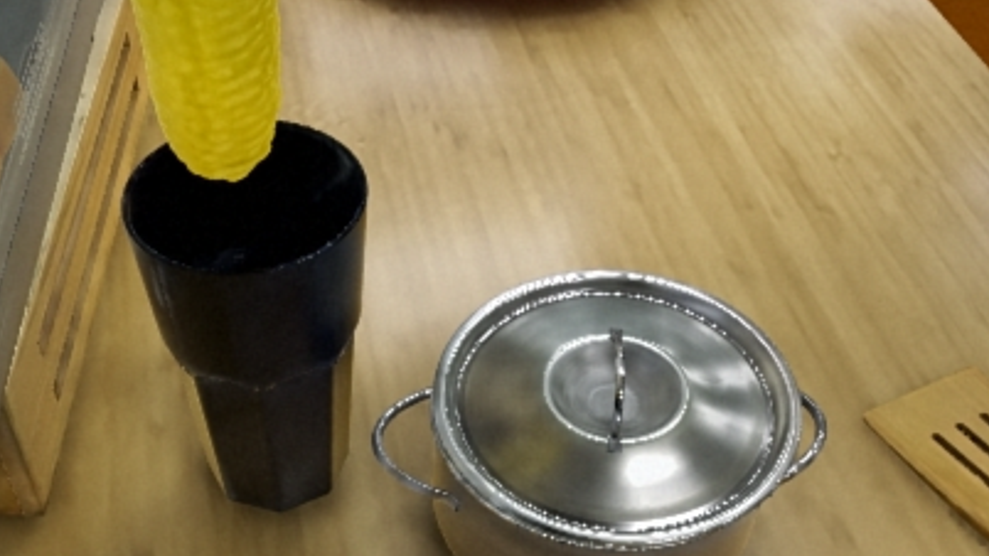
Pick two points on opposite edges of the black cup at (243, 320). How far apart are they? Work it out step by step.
True span ~ 6.7 cm
Endpoints: (167, 346), (364, 281)
Apparent span = sqrt((364 - 167)**2 + (346 - 281)**2) = 207 px
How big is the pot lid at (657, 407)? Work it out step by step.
True span ~ 12.1 cm
Endpoints: (433, 407), (802, 407)
Apparent span = 802 - 433 = 369 px
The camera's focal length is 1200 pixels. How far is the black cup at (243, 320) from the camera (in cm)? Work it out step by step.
Depth = focal length * true span / apparent span = 1200 * 6.7 / 207 = 38.8 cm
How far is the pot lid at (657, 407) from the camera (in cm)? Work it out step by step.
Depth = focal length * true span / apparent span = 1200 * 12.1 / 369 = 39.3 cm
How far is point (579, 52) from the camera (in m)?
0.64
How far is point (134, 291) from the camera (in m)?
0.54
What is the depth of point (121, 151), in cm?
57.8
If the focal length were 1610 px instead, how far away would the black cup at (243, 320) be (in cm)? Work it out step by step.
Depth = focal length * true span / apparent span = 1610 * 6.7 / 207 = 52.1 cm
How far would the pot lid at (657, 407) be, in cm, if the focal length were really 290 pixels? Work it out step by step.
Depth = focal length * true span / apparent span = 290 * 12.1 / 369 = 9.5 cm
